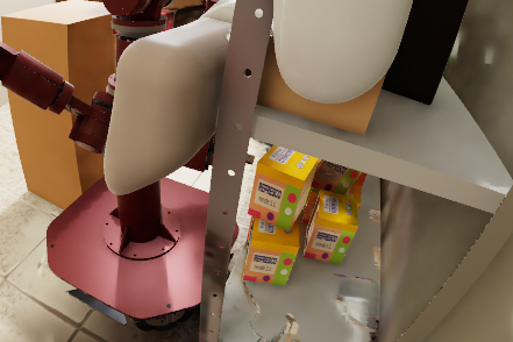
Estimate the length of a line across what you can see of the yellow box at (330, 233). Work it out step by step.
True span ~ 14.7 cm
Opposite edges: (324, 261), (340, 194)
Span in the image = sqrt((340 - 324)**2 + (261 - 194)**2) = 69 px
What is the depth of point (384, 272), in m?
0.694
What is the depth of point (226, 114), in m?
0.294
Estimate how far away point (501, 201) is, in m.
0.273
